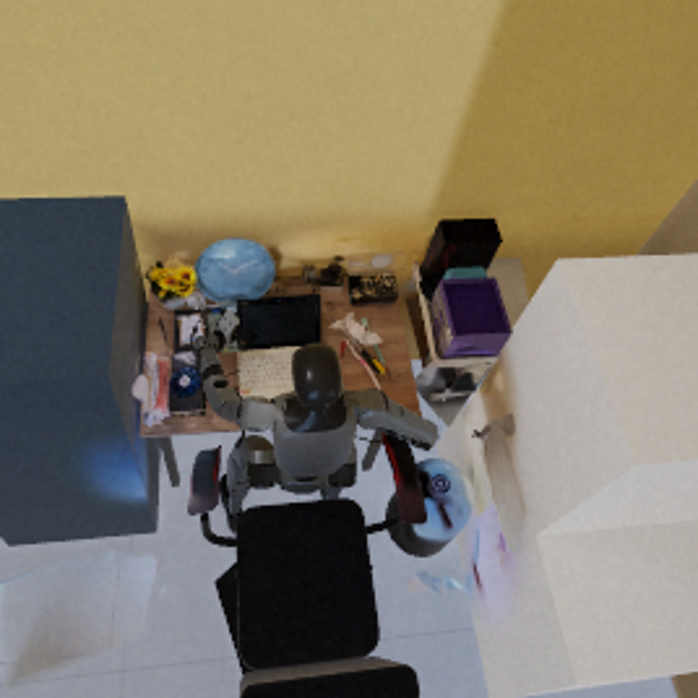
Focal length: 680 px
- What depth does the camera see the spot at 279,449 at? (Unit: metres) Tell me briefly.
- Approximately 1.74 meters.
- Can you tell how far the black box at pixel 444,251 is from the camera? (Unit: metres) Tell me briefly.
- Approximately 2.03 meters.
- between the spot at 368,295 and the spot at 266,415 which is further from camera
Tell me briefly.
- The spot at 368,295 is deeper.
